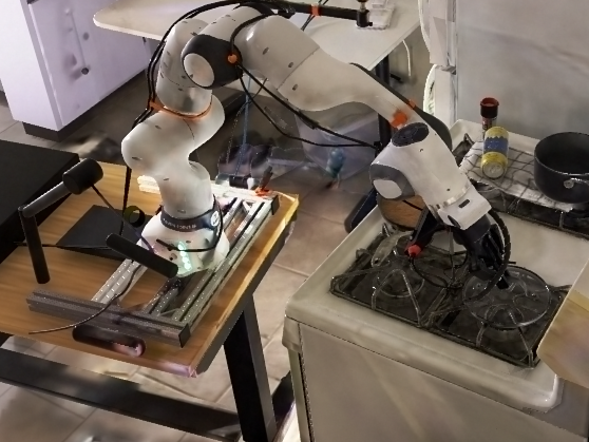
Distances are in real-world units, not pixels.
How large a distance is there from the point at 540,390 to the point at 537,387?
0.013 m

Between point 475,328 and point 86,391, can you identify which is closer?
point 475,328

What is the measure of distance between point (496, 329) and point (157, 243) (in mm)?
818

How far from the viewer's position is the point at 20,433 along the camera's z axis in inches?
111.16

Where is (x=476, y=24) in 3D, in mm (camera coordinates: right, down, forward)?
(431, -465, 2099)

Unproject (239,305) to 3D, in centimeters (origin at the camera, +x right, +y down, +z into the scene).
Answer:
(-12.7, 19.5, 214.4)

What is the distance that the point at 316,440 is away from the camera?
2.008m

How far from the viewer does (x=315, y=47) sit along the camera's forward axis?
1.606 metres

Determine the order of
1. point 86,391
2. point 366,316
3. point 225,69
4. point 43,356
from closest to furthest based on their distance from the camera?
point 225,69, point 366,316, point 86,391, point 43,356

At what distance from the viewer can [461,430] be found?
5.527 ft

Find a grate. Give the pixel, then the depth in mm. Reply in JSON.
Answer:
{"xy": [384, 231], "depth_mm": 1929}

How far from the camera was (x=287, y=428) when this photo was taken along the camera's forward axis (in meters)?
2.586

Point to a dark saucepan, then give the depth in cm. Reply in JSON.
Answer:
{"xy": [555, 162], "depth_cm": 199.3}

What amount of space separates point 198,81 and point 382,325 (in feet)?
1.869

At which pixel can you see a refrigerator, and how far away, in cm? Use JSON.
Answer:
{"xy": [442, 41], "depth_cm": 218.1}

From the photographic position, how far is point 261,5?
1711 millimetres

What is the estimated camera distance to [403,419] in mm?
1772

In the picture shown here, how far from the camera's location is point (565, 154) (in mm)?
1987

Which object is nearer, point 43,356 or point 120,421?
point 120,421

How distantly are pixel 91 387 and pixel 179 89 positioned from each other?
1.267 metres
